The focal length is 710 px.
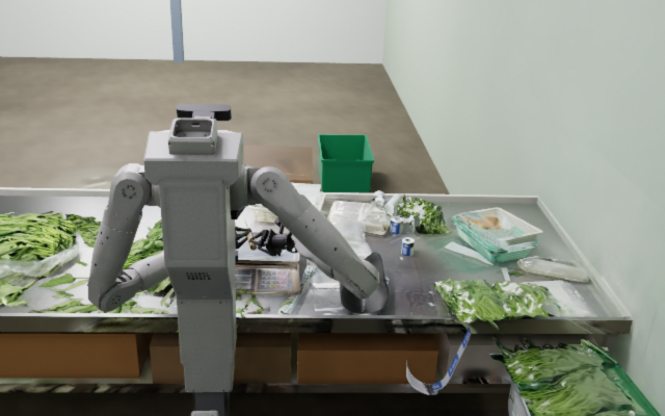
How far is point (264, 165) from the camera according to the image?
4617 mm

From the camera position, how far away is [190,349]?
2.444m

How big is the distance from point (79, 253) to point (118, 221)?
3.288 ft

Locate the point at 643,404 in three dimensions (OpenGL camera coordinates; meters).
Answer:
(1.088, -0.685, -2.497)

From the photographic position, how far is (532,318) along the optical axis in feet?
8.941

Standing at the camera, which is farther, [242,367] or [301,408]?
[301,408]

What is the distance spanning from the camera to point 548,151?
363.1 cm

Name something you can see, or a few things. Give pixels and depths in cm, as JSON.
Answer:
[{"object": "plastic baskets", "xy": [504, 229], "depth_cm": 337.1}]

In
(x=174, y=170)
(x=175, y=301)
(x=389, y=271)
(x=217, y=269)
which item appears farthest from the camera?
(x=389, y=271)

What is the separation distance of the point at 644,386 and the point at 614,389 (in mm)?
229

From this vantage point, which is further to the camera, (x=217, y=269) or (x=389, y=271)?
(x=389, y=271)

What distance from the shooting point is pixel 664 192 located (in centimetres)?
253.2

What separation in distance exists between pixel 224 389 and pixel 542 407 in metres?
1.106

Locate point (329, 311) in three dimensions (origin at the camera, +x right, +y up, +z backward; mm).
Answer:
(-10, -402, -2776)

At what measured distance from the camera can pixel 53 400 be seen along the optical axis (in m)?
3.381

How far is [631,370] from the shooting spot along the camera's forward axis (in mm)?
2766

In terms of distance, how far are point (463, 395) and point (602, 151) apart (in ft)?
4.453

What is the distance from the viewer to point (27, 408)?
3.331m
